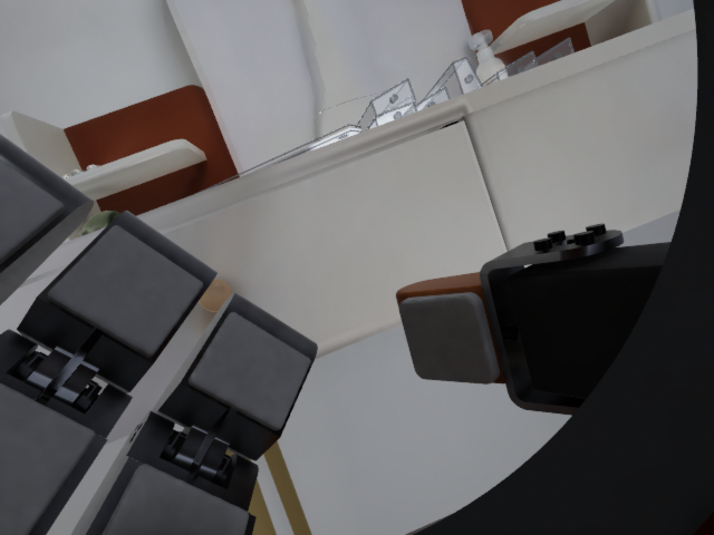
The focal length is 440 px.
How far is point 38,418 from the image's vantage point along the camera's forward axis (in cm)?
8.3

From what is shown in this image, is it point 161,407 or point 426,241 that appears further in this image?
point 426,241

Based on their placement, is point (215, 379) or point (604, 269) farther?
point (215, 379)

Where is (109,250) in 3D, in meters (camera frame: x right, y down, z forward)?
(-0.059, -0.004, 0.105)

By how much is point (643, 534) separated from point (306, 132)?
656 mm

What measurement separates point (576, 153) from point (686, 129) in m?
0.085

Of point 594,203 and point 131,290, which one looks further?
point 594,203

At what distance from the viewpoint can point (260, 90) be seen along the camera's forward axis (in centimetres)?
62.1

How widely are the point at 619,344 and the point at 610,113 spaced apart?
0.282 m

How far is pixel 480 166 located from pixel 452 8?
18.41 inches

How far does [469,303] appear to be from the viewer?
10.2 centimetres

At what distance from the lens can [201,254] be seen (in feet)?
0.914

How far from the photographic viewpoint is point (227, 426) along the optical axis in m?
0.110

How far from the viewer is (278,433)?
0.366ft

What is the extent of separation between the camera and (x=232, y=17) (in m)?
0.607

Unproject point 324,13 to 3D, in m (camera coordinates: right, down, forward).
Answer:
(-0.045, -0.347, 0.598)

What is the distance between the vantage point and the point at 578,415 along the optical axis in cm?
1.5

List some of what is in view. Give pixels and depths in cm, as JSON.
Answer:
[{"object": "clear long bar", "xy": [405, 89], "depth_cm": 33.6}, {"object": "white shelf", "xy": [173, 149], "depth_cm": 51.8}]
